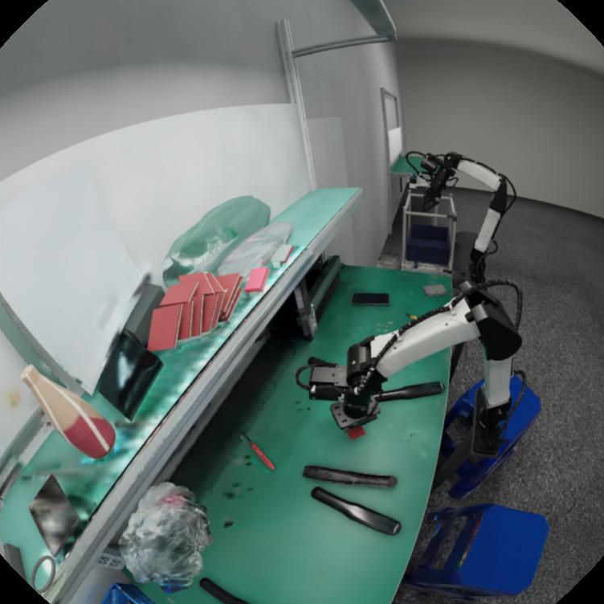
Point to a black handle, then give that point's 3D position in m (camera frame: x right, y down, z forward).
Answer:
(354, 515), at (0.118, 0.479, 0.471)

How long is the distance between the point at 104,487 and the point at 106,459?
0.046 m

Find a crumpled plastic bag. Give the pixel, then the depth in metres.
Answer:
[149, 545], 0.367 metres

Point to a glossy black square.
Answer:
(126, 383)

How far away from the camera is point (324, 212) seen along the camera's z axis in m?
0.873

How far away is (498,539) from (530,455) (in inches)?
38.40

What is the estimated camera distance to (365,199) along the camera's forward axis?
2.148 m

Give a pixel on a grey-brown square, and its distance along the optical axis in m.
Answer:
(55, 483), 0.222 m

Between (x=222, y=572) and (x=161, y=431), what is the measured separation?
44.9 centimetres

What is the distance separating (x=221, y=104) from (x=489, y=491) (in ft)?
6.863

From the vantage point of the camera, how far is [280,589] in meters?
0.351

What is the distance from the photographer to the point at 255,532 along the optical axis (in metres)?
0.477

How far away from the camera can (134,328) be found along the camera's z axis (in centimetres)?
43.6

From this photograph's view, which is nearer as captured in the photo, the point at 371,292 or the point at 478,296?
the point at 478,296

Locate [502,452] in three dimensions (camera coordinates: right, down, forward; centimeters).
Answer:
(79.9, 60.2, 75.9)

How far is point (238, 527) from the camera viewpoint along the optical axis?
489 mm

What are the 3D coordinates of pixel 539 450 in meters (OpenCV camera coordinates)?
(1.473, 0.928, 1.043)

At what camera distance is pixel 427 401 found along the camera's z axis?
2.258 feet

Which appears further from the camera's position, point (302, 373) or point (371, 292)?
point (371, 292)

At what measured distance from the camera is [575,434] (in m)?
0.992

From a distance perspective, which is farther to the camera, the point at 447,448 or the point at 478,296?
the point at 447,448
